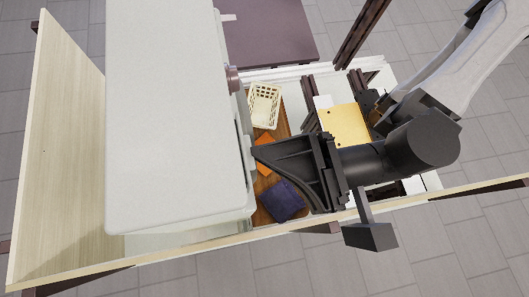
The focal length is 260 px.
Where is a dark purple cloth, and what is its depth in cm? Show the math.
Pixel: (282, 202)
Edges: (271, 186), (292, 215)
Span in pixels = √((292 - 271)² + (215 - 186)²) = 36 px
Physical span ≈ 9.7 cm
Depth = focal length × physical span / span in pixels = 260 × 9.7 / 36 = 70.1 cm
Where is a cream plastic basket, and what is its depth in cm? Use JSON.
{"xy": [262, 115], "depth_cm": 83.1}
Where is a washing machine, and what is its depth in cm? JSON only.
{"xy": [173, 188], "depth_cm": 26.7}
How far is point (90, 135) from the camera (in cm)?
68.4
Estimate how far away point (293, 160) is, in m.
0.333
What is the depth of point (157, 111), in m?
0.297
